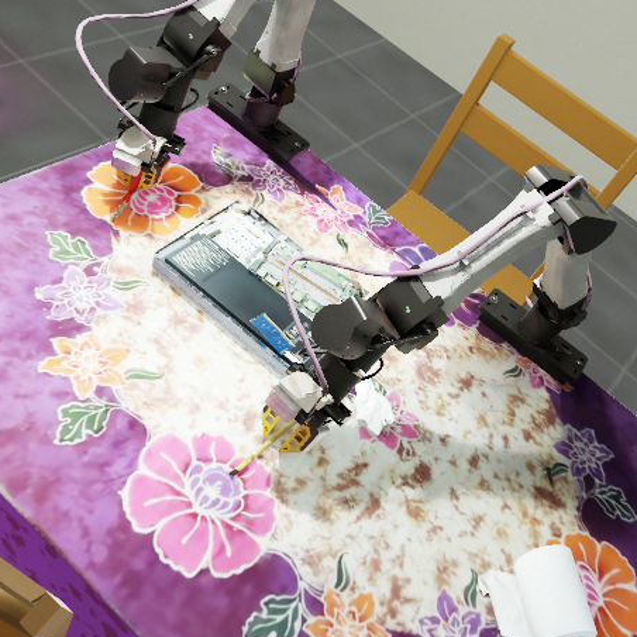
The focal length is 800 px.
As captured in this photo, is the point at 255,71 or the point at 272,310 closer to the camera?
the point at 272,310

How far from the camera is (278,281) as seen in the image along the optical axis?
1200 millimetres

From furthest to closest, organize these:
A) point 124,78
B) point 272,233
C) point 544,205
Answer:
point 272,233 → point 124,78 → point 544,205

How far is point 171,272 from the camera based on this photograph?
1152 mm

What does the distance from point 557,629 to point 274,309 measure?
55.8 cm

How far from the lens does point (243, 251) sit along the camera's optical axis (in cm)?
123.3

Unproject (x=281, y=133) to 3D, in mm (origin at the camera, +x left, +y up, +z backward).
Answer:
(67, 331, -1427)

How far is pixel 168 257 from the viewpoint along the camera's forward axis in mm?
1161

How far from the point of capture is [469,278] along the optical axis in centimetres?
97.9

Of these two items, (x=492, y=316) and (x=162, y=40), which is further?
(x=492, y=316)

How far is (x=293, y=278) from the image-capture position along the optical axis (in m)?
1.22

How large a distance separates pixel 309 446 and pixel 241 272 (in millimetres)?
297

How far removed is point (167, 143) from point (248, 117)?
26.5cm

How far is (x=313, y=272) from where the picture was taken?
1.24m

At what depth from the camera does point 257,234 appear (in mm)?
1263

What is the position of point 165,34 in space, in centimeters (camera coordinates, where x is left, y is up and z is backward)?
(21.8, 40.4, -113.7)

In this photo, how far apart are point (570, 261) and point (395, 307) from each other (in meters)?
0.27
